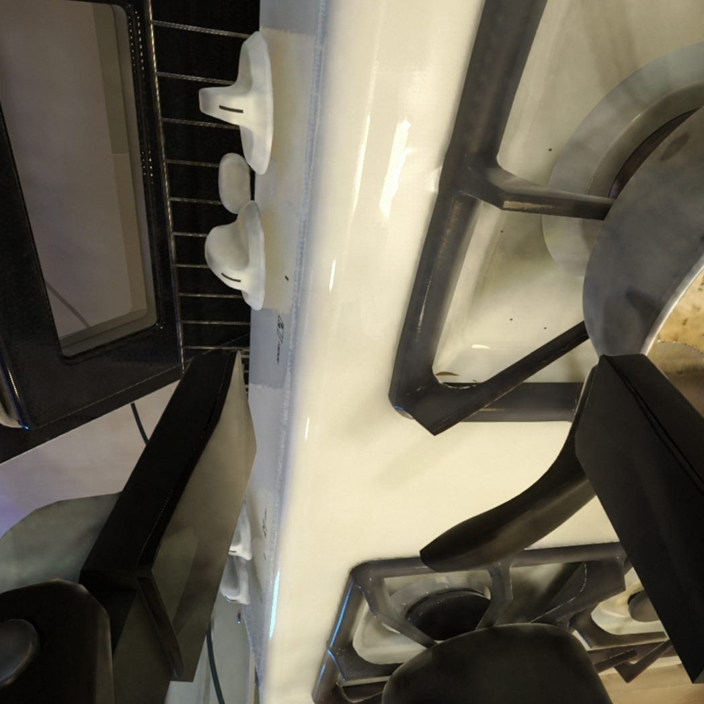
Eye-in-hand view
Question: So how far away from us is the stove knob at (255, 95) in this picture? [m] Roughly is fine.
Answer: Approximately 0.19 meters.

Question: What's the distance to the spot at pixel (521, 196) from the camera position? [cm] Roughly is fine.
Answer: Close to 17 centimeters.

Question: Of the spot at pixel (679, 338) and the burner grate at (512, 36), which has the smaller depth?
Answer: That would be the burner grate at (512, 36).

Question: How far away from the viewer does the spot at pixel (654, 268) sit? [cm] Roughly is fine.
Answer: 14 centimeters.

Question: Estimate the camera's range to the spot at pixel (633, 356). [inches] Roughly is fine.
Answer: Approximately 3 inches.

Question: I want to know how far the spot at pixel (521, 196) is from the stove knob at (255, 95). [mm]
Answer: I'd say 112 millimeters.

